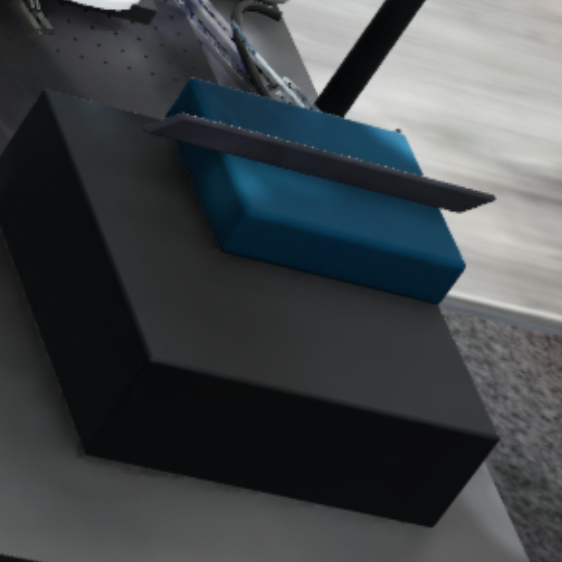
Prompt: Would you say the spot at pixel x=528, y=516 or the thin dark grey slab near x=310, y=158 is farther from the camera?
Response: I think the spot at pixel x=528, y=516.

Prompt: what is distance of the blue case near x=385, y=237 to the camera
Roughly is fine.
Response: Depth: 13 ft.

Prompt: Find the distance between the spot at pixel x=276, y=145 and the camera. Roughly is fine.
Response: Roughly 13 ft.

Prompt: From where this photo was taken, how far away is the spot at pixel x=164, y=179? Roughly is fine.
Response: About 13 ft from the camera.

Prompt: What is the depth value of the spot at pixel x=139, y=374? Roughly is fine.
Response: The depth is 12 ft.

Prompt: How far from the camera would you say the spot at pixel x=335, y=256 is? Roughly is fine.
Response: Maybe 13 ft.

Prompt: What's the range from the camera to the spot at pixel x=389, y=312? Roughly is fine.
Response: That's 13 ft.

